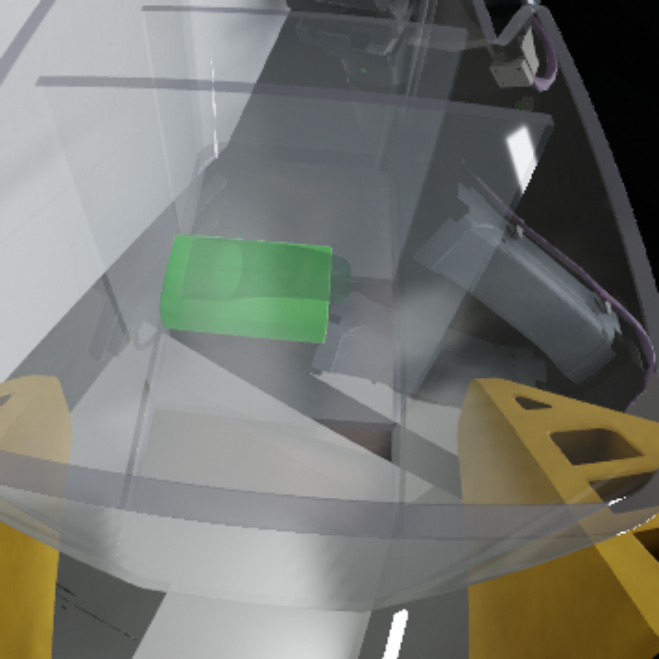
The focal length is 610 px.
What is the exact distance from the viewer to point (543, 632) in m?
0.062

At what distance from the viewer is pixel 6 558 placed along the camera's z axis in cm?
6.7

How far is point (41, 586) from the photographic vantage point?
79 mm

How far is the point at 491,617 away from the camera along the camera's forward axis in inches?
3.14

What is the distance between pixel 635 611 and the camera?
0.045 meters
